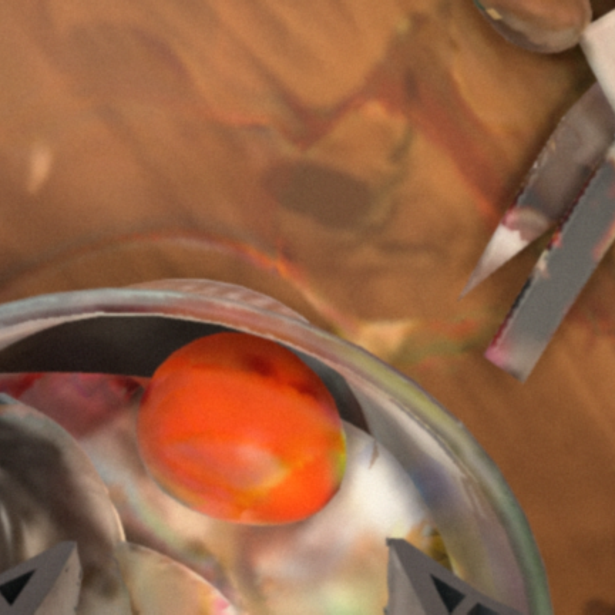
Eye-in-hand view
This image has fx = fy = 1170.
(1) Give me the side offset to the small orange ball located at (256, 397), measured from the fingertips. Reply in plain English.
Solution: It's 2 mm to the right.
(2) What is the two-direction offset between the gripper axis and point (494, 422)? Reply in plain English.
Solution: It's 51 mm to the right and 26 mm down in the gripper's frame.
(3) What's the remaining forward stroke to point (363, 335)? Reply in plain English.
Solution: 118 mm or so.
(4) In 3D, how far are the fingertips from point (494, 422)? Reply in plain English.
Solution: Approximately 131 mm.
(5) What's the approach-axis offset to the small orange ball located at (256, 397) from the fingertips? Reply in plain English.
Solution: 46 mm from the fingertips.
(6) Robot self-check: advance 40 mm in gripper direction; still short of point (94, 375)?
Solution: yes
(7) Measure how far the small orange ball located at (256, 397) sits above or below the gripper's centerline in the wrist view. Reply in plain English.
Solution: 7 mm up in the wrist view.
